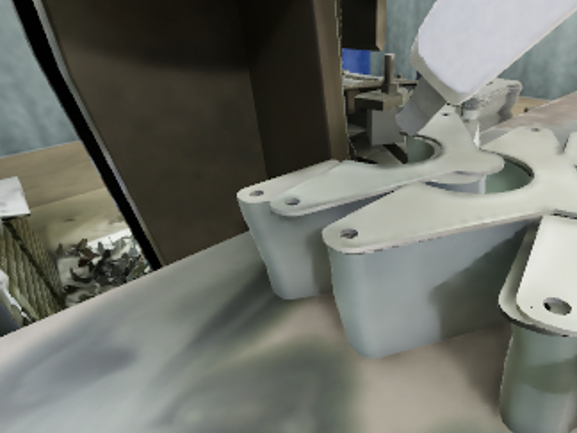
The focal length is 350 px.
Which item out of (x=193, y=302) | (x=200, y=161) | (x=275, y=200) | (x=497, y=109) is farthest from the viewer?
(x=497, y=109)

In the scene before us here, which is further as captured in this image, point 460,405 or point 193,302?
point 193,302

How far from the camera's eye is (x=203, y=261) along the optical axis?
0.788ft

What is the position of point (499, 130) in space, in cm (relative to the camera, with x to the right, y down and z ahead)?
(25.8, -10.3, 39.6)

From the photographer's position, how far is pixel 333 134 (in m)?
0.296

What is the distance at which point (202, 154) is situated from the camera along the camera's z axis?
36.9 centimetres

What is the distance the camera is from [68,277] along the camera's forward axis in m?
1.638

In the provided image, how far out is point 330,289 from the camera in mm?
195

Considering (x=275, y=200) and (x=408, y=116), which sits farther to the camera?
(x=408, y=116)

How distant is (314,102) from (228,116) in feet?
0.364

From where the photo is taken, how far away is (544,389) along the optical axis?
0.323 ft

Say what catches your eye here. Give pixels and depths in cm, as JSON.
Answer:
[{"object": "plate", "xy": [455, 141], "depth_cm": 21.5}]

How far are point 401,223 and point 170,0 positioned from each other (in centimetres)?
28.1

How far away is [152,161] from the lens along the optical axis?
0.347m

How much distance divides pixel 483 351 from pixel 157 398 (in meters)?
0.146

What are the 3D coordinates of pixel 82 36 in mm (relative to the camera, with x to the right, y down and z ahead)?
(-144, -129, 291)

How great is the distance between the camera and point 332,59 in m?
0.275

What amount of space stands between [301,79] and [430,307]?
21.8 cm
